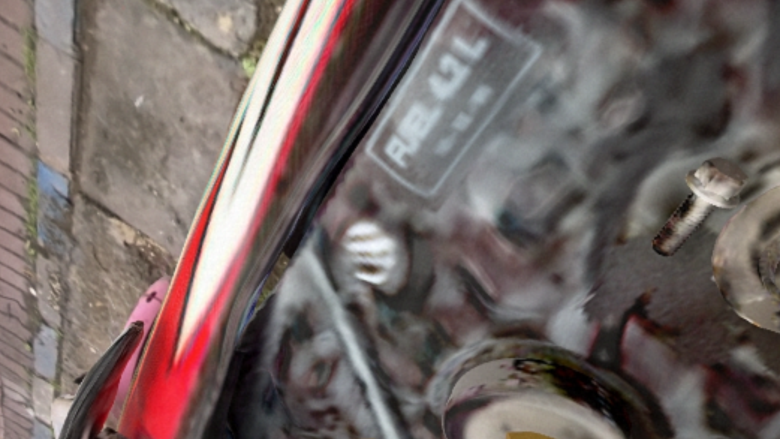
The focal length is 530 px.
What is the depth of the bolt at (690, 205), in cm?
13.2
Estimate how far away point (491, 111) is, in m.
0.14
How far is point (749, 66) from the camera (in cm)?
12.7
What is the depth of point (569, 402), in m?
0.16
